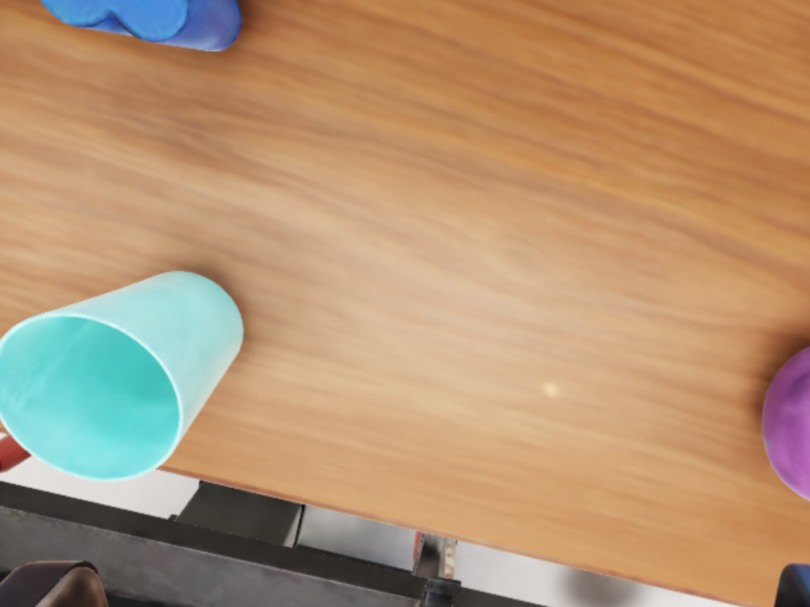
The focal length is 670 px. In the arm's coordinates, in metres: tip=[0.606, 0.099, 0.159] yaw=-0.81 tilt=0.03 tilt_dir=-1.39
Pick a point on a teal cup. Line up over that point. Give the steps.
Teal cup: at (93, 418)
Going straight down, the gripper lands at: (475, 266)
Offset right in the picture: about -0.114 m
Offset up in the picture: about -0.035 m
Picture right, in the arm's axes = (cos(yaw), sin(yaw)) = (cos(-0.81), sin(-0.81)) = (0.689, -0.724)
Picture up, in the arm's axes = (-sin(yaw), cos(yaw)) = (0.724, 0.689)
Move = offset right * picture right + offset up * picture up = -0.114 * (0.689, -0.724) + (-0.035) * (0.724, 0.689) = (-0.104, 0.058) m
New position = tip + move = (0.606, 0.099) + (-0.104, 0.058) = (0.502, 0.157) m
Distance to move = sqrt((-0.104)^2 + 0.058^2) = 0.119 m
Already lined up (within 0.02 m)? 0.119 >= 0.02, so no
